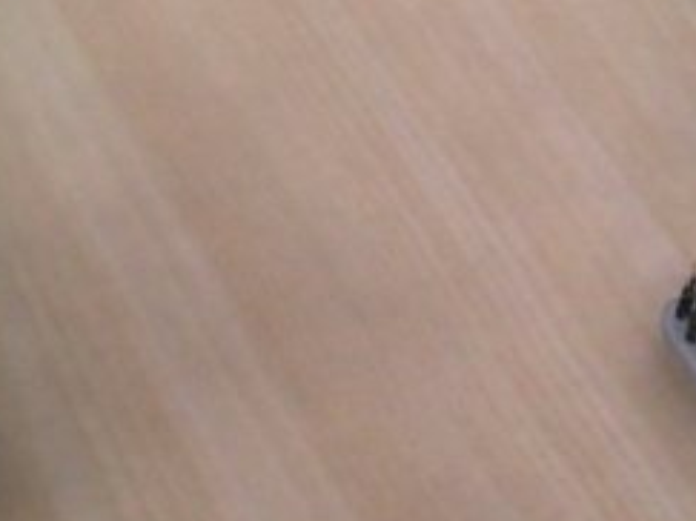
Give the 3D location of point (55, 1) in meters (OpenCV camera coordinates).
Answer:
(-0.061, -0.054, 0.557)

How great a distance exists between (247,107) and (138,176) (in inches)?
1.05

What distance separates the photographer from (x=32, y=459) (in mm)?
496

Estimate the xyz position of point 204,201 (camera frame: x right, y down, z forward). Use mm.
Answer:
(-28, -12, 526)

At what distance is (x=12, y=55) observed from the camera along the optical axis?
549 mm

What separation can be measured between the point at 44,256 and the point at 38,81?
0.04 m

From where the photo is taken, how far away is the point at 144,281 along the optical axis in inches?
20.33

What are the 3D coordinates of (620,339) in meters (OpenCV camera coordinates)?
(0.051, 0.015, 0.504)

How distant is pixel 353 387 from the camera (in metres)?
0.50

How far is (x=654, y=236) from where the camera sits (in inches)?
20.32

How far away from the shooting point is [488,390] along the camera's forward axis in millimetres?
499

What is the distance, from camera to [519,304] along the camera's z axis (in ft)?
1.67

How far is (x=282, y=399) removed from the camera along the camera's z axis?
0.50 meters

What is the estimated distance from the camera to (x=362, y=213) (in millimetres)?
523
